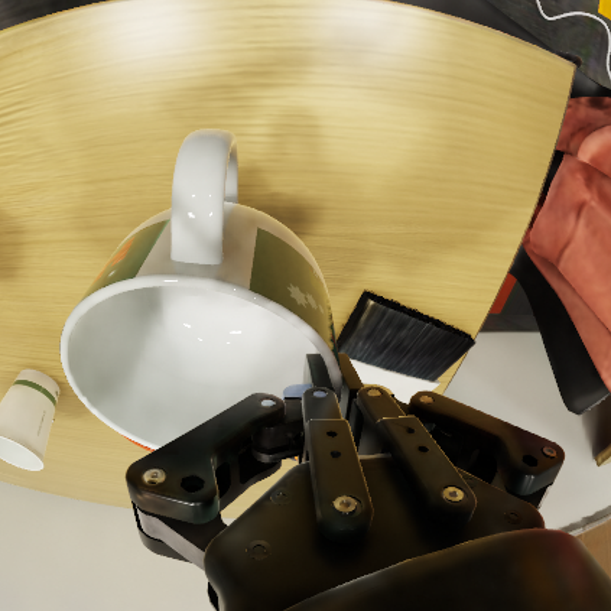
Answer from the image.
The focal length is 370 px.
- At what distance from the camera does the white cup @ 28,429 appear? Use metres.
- 0.311 m
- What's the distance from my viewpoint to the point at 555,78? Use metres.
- 0.204 m
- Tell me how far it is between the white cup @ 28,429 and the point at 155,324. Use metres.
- 0.269 m
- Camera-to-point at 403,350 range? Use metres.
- 0.353 m
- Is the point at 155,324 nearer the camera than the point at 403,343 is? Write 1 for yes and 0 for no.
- 1
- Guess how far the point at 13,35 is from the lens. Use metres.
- 0.147 m
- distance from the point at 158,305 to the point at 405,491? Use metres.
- 0.175 m
